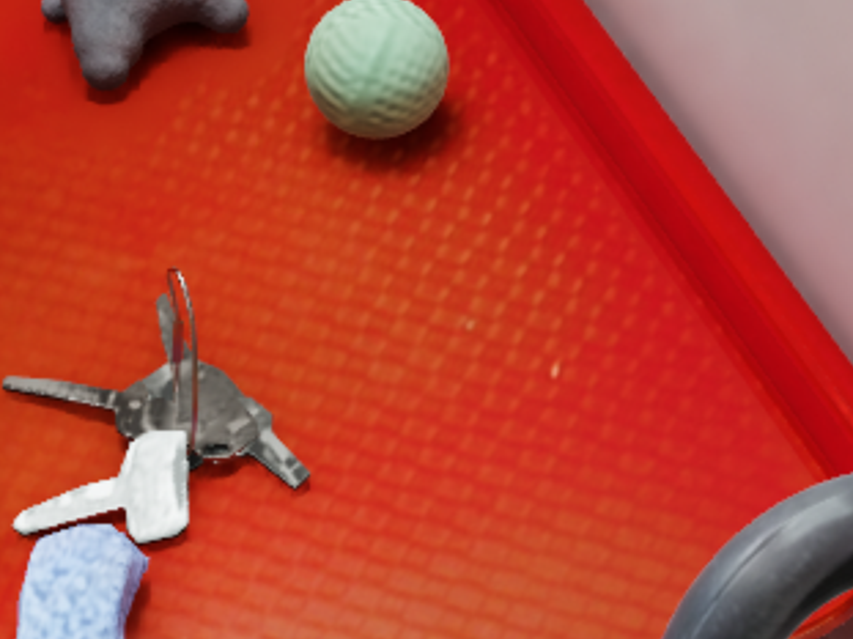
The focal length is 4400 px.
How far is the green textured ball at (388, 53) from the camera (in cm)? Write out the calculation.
True span ~ 4.1 cm
Edge pixels: (325, 117), (427, 15)
Span in the image = sqrt((427 - 325)**2 + (117 - 15)**2) = 144 px
Distance = focal length * true span / span in the image = 4400 * 4.1 / 144 = 125.3 cm
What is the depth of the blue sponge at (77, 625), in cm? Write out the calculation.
True span ~ 2.7 cm
Edge pixels: (19, 614), (122, 634)
Span in the image = sqrt((122 - 19)**2 + (634 - 614)**2) = 105 px
Distance = focal length * true span / span in the image = 4400 * 2.7 / 105 = 113.1 cm
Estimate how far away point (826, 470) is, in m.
1.16
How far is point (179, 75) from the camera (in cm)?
129.7
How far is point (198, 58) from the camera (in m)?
1.30
